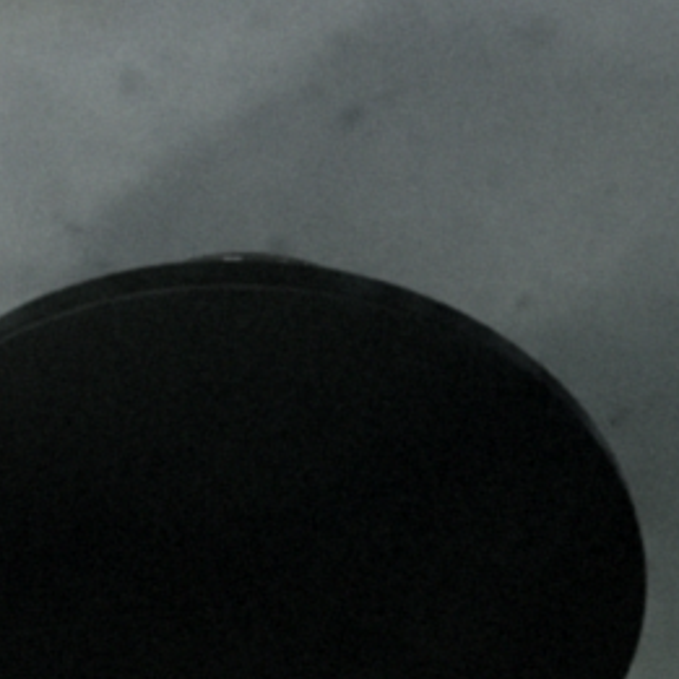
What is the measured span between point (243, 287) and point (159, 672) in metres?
0.033

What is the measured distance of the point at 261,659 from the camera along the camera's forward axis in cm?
13.1

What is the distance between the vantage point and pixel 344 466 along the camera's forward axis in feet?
0.399

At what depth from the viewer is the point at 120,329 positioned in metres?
0.116

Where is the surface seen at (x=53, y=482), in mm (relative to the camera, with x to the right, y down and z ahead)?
(-19, 10, 122)

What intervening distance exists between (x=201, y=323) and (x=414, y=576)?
25 mm

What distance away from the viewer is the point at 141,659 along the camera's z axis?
0.430 ft

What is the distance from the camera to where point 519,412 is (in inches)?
4.74

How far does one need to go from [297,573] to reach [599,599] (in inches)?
0.85

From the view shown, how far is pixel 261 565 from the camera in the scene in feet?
0.414

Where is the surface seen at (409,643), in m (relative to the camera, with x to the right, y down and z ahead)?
(0.005, 0.022, 0.131)

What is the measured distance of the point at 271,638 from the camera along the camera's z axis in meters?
0.130

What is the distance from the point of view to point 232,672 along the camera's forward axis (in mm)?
132

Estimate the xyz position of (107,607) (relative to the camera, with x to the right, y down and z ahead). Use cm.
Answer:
(-1.6, 1.9, 12.8)

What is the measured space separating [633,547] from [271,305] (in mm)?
32

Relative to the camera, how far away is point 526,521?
125 mm

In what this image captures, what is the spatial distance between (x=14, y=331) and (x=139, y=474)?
0.043ft

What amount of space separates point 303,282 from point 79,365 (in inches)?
0.61
